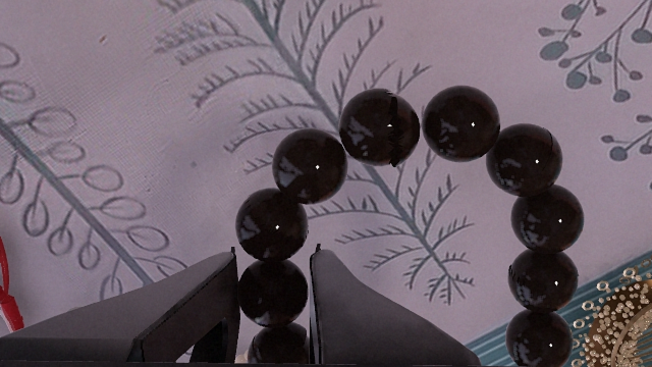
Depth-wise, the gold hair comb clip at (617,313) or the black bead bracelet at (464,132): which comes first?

The black bead bracelet is nearer the lens.

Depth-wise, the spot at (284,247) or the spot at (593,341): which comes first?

The spot at (284,247) is nearer the lens.

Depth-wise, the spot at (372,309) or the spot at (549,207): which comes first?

The spot at (372,309) is nearer the lens.

